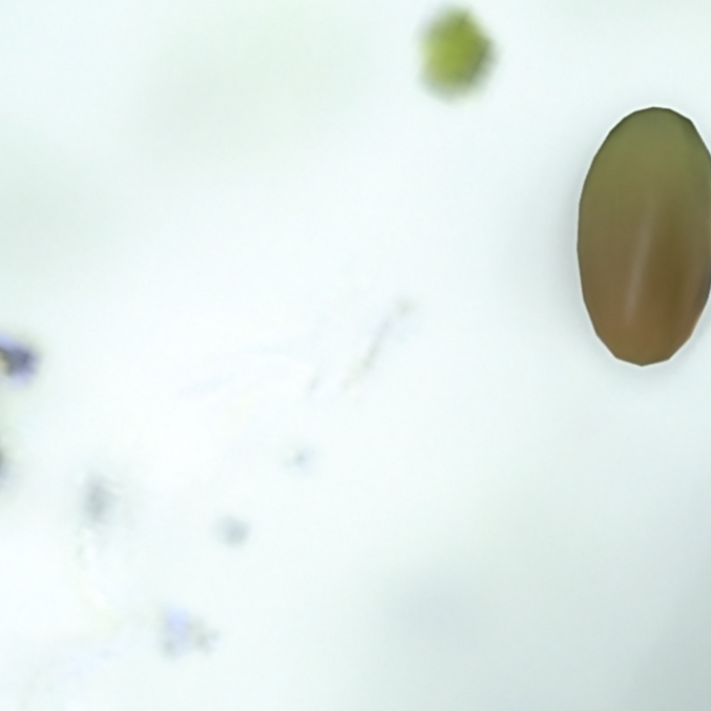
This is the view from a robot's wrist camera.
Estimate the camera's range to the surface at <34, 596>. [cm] 15.2 cm
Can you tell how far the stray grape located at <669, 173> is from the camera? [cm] 12.8 cm
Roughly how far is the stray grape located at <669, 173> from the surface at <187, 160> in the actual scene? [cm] 5.1 cm
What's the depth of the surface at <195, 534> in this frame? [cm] 14.9 cm
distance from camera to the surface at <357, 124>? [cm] 13.6 cm
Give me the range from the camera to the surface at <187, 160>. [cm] 13.9 cm
